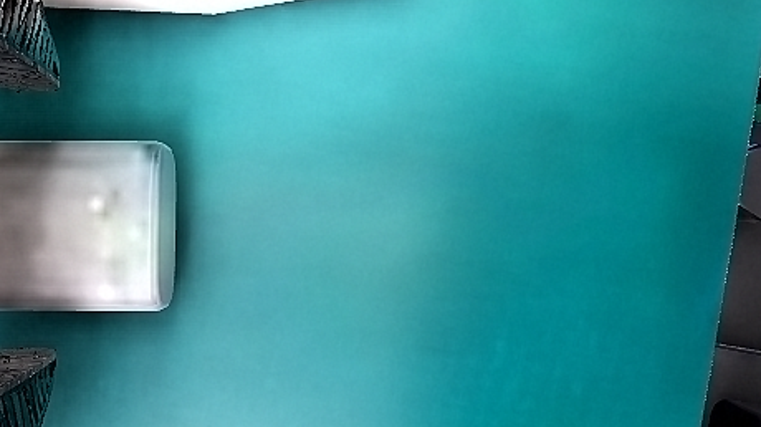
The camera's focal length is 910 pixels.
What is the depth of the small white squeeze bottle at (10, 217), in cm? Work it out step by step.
Real size ≈ 3.5 cm
Endpoints: (10, 140), (10, 309)
Size in the image = 309 - 140 = 169 px
Depth = focal length · real size / size in the image = 910 · 3.5 / 169 = 18.8 cm
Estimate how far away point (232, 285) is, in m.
0.204
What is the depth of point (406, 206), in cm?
20.4
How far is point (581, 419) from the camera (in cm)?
20.4
